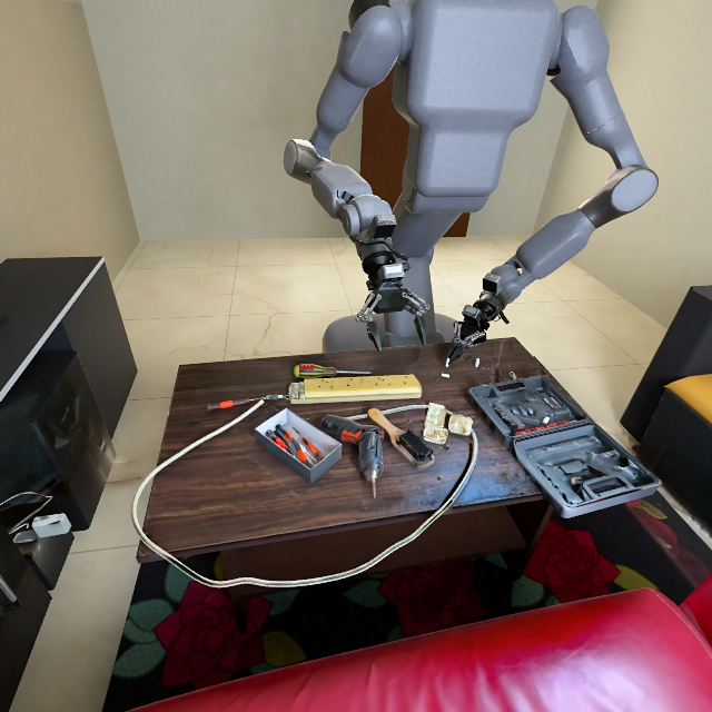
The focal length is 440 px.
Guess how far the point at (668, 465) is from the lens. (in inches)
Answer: About 54.9 inches from the camera.
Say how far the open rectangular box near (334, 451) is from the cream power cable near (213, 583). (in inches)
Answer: Looks like 11.5 inches.
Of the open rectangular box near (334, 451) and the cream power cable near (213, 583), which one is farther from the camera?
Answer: That would be the open rectangular box.
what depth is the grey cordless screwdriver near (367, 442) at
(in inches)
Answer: The grey cordless screwdriver near (367, 442) sits about 33.0 inches away.
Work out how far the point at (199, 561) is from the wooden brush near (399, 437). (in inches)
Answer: Best guess: 27.1 inches.
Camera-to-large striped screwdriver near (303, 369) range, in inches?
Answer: Around 40.7 inches.
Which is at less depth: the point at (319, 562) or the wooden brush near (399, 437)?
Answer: I'd say the wooden brush near (399, 437).
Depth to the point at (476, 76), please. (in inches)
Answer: Somewhere near 34.6 inches.
